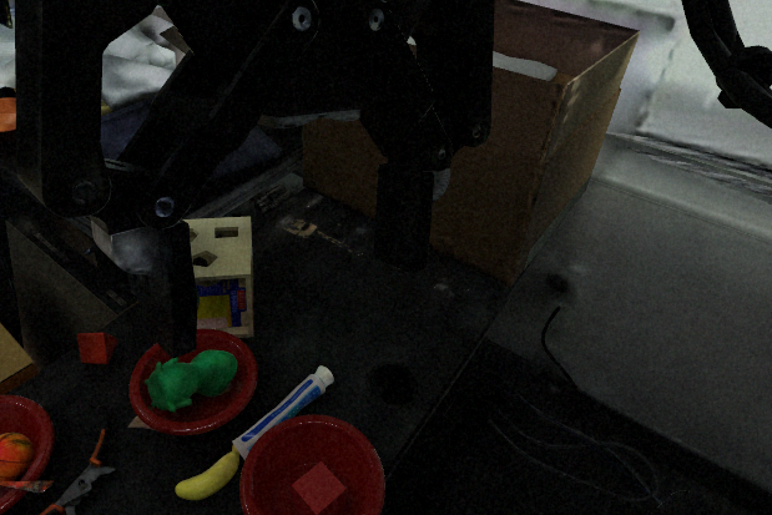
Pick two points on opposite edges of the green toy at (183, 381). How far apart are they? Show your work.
Physical size ≈ 12.3 cm
Opposite edges: (148, 392), (236, 366)
Size in the image = √((236 − 148)² + (392 − 366)²) = 92 px
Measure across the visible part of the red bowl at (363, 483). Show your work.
Physical size ≈ 17.4 cm
Opposite edges: (239, 486), (385, 486)
Size in the image = 385 − 239 = 146 px
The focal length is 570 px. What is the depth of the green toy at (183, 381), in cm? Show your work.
Distance = focal length × physical size / size in the image = 570 × 12.3 / 92 = 76.2 cm
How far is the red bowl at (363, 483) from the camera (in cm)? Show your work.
Distance = focal length × physical size / size in the image = 570 × 17.4 / 146 = 67.9 cm
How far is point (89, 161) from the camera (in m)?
0.121
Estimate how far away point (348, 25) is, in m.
0.158
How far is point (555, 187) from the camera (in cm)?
101.7
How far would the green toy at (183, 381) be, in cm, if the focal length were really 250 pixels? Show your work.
Distance = focal length × physical size / size in the image = 250 × 12.3 / 92 = 33.4 cm
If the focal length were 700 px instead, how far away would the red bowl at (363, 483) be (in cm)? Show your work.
Distance = focal length × physical size / size in the image = 700 × 17.4 / 146 = 83.4 cm
